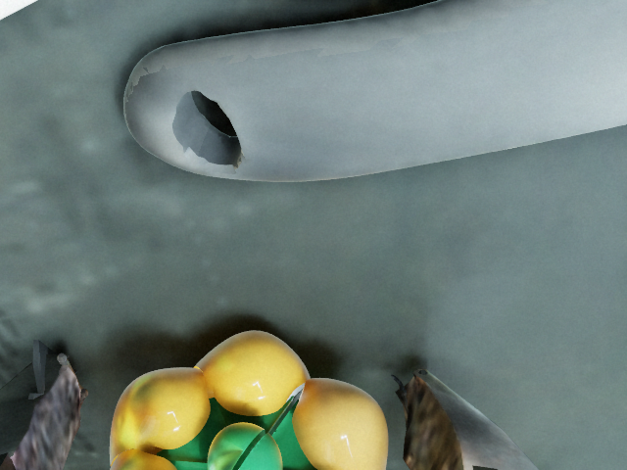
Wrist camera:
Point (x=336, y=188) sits 4.8 cm from the gripper's fingertips.
